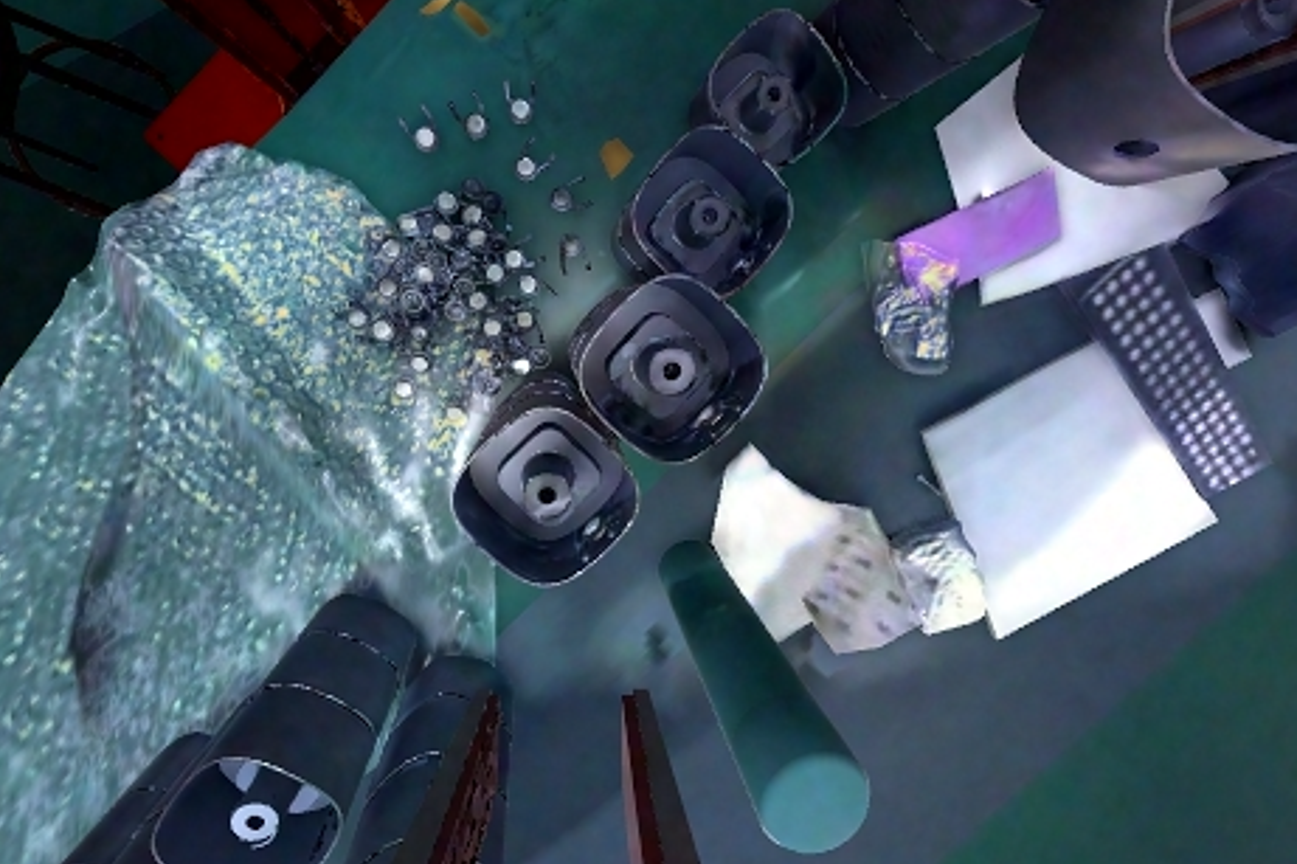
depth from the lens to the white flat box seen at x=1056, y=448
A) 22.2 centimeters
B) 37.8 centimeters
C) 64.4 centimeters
B)
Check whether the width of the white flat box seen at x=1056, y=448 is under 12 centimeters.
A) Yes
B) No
B)
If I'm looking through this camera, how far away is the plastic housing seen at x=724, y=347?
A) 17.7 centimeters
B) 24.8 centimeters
B)
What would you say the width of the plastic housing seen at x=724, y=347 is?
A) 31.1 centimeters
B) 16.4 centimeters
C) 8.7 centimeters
C)
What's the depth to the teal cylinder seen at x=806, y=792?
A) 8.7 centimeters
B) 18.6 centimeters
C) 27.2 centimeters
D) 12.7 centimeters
B)
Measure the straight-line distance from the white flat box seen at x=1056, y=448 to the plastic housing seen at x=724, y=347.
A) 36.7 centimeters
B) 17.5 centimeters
A)
